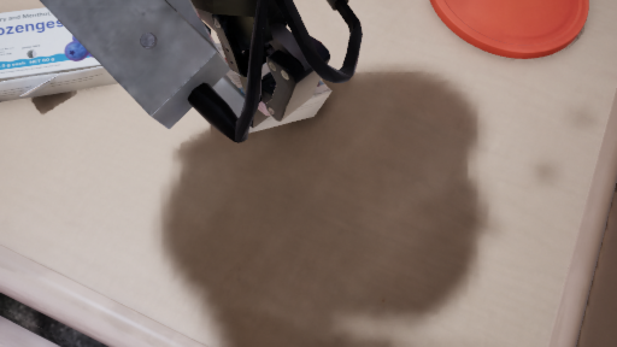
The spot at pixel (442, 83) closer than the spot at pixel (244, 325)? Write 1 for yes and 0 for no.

0

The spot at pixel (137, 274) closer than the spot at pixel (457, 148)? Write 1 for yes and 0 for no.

1

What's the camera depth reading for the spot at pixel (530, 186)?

0.538 m

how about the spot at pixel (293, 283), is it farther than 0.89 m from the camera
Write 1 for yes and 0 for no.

0

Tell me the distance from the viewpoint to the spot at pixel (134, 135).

0.517 m

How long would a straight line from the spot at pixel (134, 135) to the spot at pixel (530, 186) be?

0.324 m

